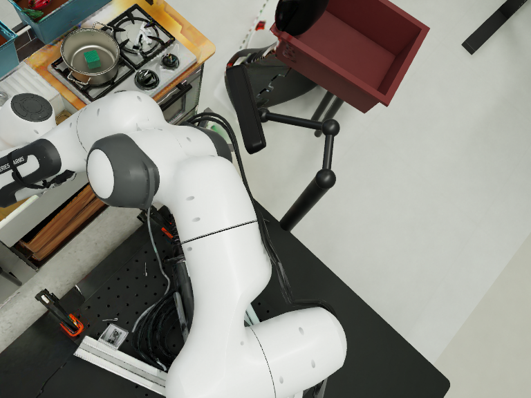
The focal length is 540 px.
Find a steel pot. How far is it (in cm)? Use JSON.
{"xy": [100, 42], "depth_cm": 133.1}
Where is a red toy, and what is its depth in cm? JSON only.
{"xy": [40, 5], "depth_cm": 120.7}
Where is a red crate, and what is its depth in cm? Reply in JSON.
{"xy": [361, 74], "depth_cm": 176.0}
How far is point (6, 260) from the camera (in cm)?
137.3
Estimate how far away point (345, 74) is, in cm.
155.6
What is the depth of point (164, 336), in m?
1.089
